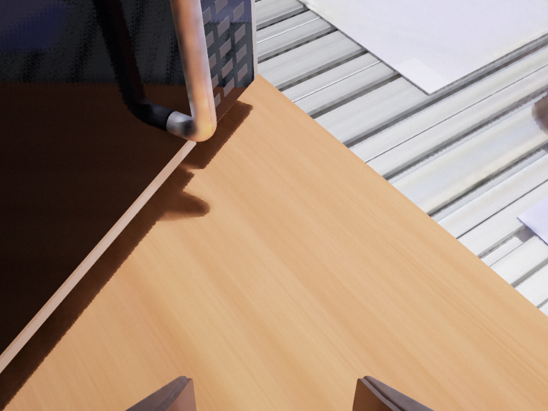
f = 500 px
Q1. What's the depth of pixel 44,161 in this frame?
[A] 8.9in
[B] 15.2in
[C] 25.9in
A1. [A] 8.9in

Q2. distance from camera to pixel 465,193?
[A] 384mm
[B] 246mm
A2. [A] 384mm

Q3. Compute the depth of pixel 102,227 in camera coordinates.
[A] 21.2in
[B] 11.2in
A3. [B] 11.2in

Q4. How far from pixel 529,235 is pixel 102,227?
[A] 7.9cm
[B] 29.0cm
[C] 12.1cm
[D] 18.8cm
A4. [B] 29.0cm

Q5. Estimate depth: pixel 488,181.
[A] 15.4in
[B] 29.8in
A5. [A] 15.4in

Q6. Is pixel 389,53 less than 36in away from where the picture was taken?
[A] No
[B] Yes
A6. [B] Yes

